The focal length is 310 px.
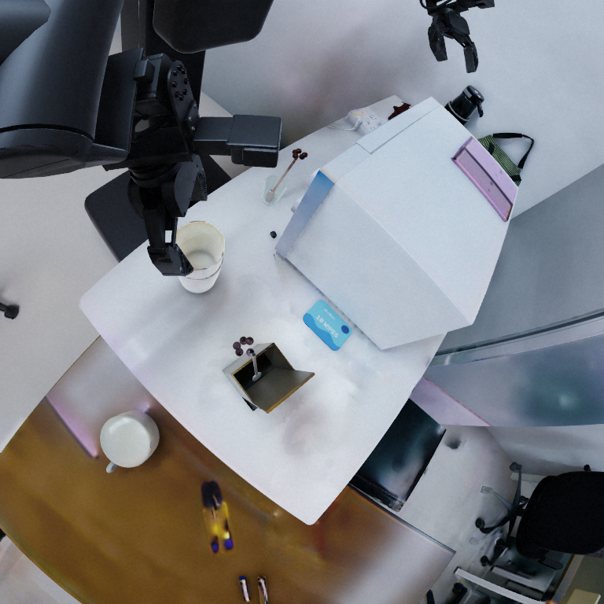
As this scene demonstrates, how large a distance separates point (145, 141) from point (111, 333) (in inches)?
14.09

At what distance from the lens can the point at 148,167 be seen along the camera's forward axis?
9.35 inches

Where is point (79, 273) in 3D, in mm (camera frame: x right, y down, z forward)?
(-982, -127, 1102)

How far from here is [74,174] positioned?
3.893 feet

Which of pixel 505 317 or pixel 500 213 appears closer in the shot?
pixel 500 213

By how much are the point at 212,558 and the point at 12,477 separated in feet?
1.404

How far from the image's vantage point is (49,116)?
0.085 metres

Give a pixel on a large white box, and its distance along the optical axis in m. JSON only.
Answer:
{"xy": [348, 236], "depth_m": 0.430}

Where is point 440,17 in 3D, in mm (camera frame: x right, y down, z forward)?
(305, -625, 414)

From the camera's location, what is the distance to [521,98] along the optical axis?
2.123ft

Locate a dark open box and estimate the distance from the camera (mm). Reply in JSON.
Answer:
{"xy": [274, 388], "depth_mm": 429}

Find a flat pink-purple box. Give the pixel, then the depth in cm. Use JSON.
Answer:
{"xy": [475, 157], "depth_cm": 50.7}

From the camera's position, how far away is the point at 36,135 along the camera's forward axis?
8.4cm

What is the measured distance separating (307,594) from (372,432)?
1.333 feet

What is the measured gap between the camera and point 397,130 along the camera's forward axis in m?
0.454

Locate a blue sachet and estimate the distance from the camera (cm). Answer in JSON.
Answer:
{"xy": [334, 335], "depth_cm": 58.9}

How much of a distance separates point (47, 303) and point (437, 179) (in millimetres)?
1470

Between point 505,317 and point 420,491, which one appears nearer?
point 505,317

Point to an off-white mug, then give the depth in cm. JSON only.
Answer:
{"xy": [152, 424], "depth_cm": 43.9}

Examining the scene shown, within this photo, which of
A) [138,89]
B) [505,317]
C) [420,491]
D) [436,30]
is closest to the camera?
[138,89]

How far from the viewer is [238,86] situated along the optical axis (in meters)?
1.390

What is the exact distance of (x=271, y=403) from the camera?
37.6 cm
